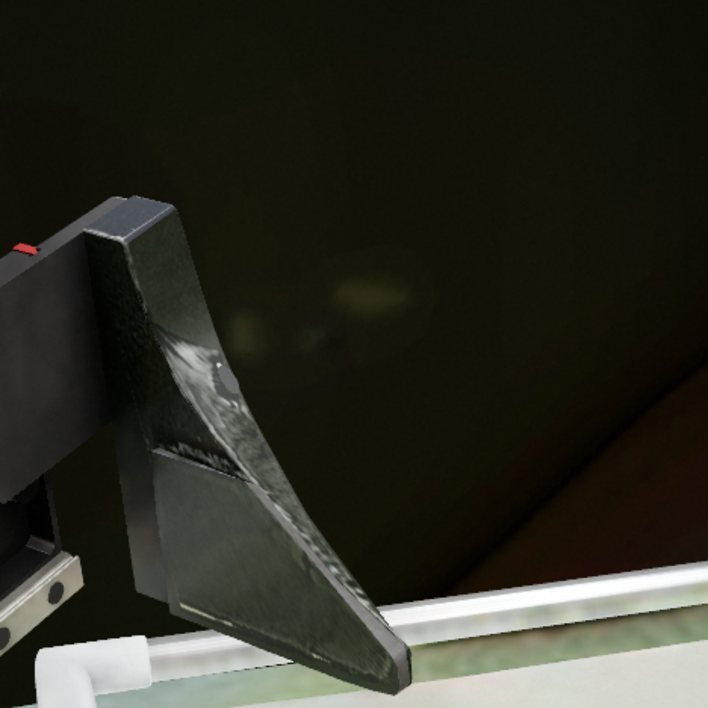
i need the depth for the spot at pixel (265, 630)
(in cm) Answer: 52.3cm
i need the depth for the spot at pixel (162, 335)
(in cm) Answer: 50.5cm
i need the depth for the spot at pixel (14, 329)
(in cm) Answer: 48.8cm
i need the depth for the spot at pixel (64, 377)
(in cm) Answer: 50.7cm
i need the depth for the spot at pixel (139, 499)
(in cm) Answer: 53.3cm
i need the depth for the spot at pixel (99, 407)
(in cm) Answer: 52.0cm
